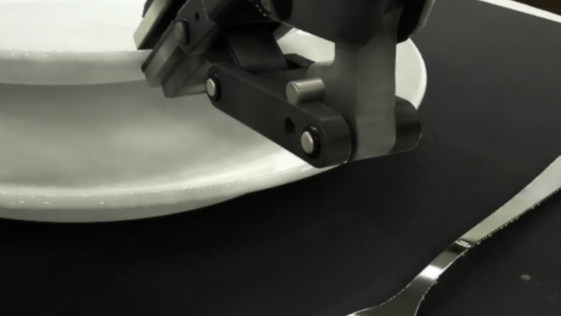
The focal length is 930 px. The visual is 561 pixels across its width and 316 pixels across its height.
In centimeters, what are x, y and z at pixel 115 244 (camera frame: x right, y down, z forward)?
(-4.8, 2.5, 27.0)

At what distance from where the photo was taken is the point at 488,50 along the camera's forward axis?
43.2 centimetres

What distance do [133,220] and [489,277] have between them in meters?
0.108

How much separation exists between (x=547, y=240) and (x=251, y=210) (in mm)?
93

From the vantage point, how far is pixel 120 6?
382 mm

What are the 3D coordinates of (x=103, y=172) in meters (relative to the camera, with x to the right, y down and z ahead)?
(-0.053, 0.004, 0.281)

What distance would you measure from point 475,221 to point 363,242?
4.1 cm

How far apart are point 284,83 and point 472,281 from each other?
3.49 inches

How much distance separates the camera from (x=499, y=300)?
0.256m

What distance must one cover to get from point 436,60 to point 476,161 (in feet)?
0.318

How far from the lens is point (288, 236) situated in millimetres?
280

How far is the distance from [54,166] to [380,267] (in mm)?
102

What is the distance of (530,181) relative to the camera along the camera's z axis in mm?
319

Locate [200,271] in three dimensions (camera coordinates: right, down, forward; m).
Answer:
(-0.022, 0.032, 0.261)

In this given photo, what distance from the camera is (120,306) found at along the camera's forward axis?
0.803 ft

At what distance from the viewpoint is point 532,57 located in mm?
427

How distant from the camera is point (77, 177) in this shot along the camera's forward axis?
0.911ft

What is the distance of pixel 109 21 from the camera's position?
14.18 inches
